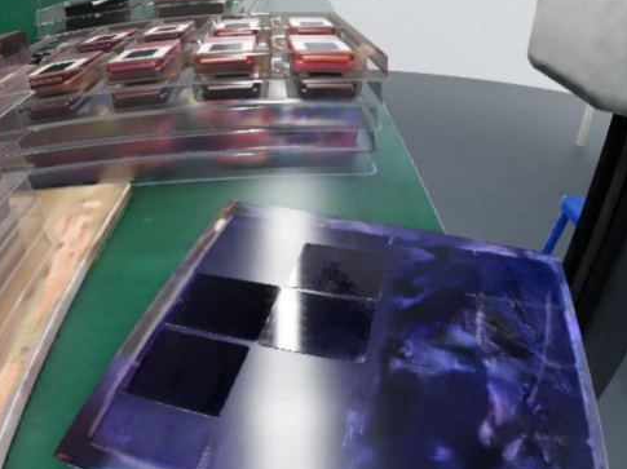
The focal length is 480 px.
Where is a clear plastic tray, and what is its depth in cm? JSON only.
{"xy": [216, 123], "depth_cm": 39.0}
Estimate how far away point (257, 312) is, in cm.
27.4
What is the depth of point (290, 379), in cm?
23.9
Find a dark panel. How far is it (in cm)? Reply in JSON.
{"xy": [307, 312], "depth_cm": 27.7}
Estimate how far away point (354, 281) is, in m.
0.303
